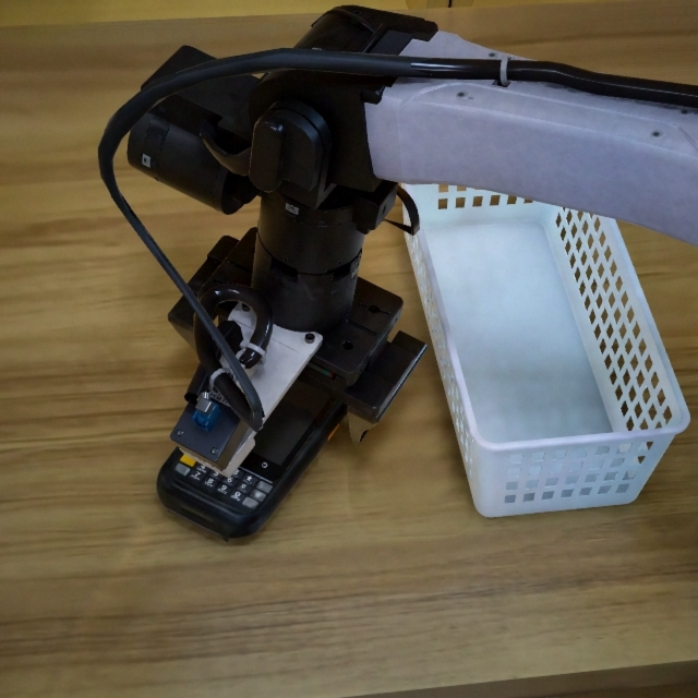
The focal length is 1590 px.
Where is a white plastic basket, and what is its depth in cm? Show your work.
Location: (526, 339)
Edges: (437, 363), (649, 308)
Apparent span = √((649 − 437)² + (363 − 308)²) = 219 px
Actual span ≈ 13.2 cm
Distance from the camera = focal length × actual span / apparent span = 1590 × 13.2 / 219 = 95.8 cm
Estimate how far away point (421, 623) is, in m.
0.887
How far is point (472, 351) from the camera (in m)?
1.019
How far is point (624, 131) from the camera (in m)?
0.674
